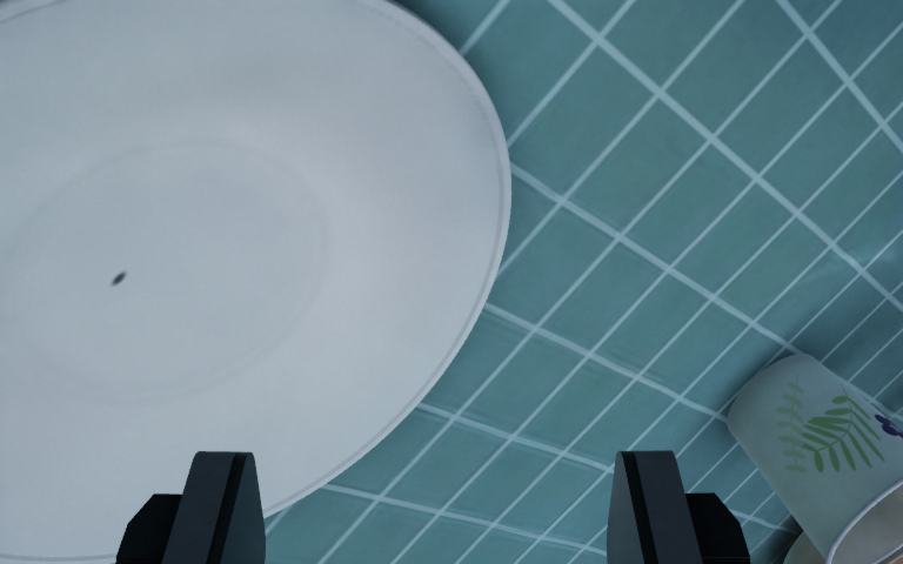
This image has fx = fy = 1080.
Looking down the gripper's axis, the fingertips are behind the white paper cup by 25 centimeters.
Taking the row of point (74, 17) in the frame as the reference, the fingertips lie below it.
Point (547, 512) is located 37 centimeters from the end effector's fingertips.
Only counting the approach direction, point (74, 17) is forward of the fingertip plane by 13 centimeters.
